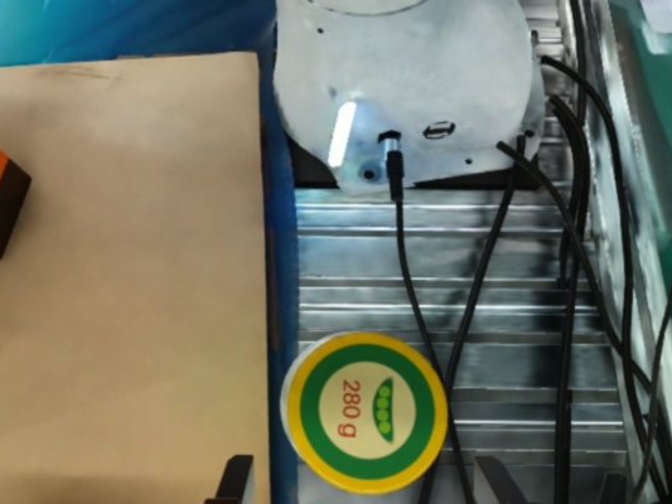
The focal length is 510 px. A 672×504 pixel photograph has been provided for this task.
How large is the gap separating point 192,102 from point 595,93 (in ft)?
1.059

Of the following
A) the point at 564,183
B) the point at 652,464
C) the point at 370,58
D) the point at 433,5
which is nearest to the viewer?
the point at 433,5

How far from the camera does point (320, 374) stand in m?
0.228

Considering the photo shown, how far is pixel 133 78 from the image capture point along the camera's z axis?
42.0 cm

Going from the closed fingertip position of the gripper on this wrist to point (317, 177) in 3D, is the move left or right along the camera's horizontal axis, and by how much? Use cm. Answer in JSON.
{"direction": "left", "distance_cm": 2.6}

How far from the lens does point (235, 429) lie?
0.330 meters

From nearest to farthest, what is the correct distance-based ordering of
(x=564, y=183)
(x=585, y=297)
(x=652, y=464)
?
(x=652, y=464)
(x=585, y=297)
(x=564, y=183)

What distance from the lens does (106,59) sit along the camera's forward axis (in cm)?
43.7

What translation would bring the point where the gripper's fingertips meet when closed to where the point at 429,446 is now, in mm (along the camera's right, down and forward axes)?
(28, -1, 25)

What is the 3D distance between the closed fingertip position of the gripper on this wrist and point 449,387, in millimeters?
159

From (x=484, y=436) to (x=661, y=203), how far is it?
10.37 inches

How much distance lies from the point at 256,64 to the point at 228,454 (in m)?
0.302

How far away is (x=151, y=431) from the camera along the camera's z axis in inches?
12.89

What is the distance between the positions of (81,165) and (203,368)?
0.612 feet

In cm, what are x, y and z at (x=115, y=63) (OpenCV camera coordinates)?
(-18.4, -15.7, 42.6)

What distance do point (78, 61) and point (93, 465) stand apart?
326 millimetres

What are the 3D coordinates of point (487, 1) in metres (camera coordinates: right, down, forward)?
(0.100, -0.165, 0.335)

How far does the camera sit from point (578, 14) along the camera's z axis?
0.416 m

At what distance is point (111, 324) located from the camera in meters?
0.351

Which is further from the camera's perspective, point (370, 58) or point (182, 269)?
point (182, 269)

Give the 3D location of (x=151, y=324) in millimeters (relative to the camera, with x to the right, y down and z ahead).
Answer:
(-127, 50, 352)

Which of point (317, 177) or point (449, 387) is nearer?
point (449, 387)

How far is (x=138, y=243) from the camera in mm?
372

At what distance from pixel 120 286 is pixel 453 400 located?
24.8cm

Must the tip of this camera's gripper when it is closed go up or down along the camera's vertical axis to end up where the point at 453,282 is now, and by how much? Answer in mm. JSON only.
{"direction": "up", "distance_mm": 61}

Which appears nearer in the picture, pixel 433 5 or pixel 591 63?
pixel 433 5

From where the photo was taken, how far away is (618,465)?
0.344 m
